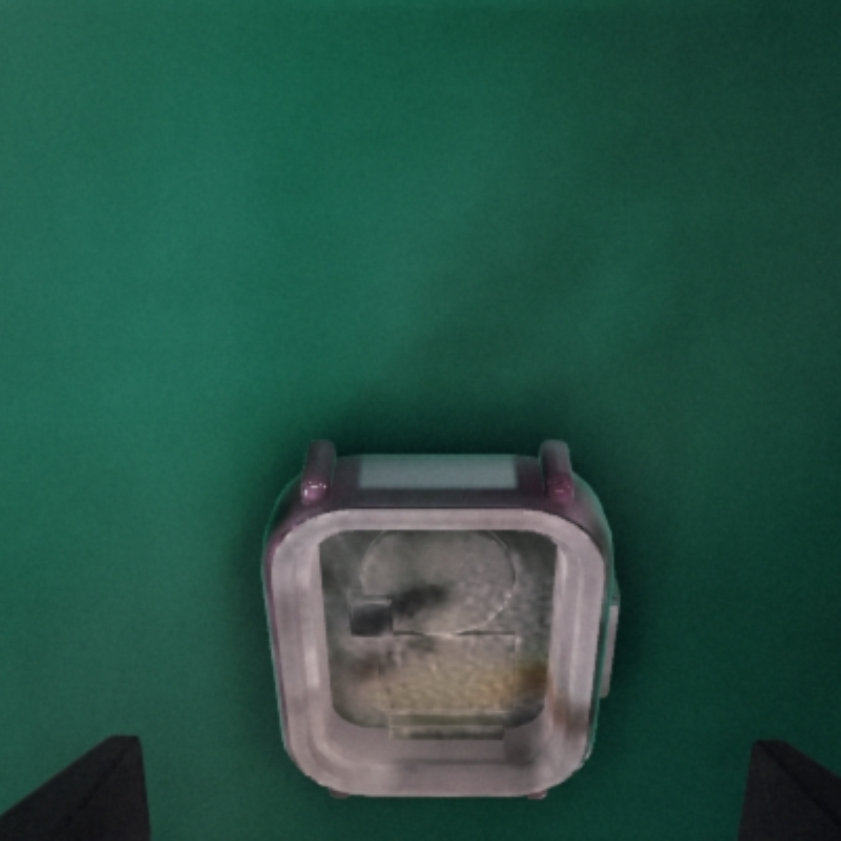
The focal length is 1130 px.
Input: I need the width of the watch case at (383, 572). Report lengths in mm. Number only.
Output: 36
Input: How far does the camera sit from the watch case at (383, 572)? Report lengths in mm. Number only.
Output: 119
